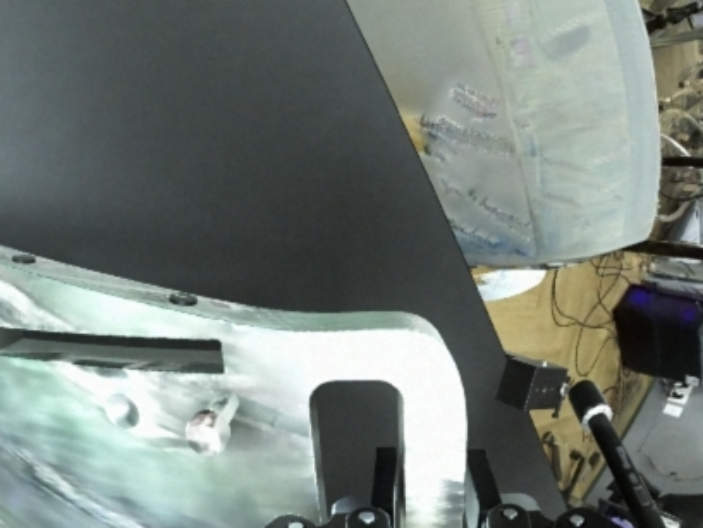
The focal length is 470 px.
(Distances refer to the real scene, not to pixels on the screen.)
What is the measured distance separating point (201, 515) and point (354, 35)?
0.925 ft

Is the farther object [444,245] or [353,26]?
[444,245]

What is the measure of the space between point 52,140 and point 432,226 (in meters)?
0.261

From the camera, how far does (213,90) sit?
24.3cm

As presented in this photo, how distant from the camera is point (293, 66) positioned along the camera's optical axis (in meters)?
0.265

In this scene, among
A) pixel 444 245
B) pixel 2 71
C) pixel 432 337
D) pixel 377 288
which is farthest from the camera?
pixel 444 245

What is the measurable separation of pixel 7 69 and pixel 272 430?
214 millimetres

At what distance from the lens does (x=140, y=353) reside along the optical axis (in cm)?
14.9

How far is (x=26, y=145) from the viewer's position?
0.632 ft

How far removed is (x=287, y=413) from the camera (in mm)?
137

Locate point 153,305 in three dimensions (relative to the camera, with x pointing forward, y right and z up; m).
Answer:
(0.132, -0.059, -0.013)

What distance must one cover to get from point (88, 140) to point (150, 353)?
0.129 meters

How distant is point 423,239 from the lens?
13.51 inches

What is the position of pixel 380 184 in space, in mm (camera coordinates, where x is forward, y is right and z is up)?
(314, 20, 54)

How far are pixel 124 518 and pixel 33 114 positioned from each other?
18.9 centimetres

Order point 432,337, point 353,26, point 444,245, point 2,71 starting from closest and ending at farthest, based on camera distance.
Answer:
point 432,337, point 2,71, point 353,26, point 444,245

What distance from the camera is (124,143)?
22.2cm

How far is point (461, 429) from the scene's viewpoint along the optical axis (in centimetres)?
13.7

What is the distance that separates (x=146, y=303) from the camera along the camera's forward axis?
13.2cm

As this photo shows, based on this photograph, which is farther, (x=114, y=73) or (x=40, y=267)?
(x=114, y=73)

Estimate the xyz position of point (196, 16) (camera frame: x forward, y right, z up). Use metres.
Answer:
(0.228, -0.090, 0.136)

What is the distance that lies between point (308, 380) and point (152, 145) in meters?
0.165

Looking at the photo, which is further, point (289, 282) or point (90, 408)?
point (289, 282)
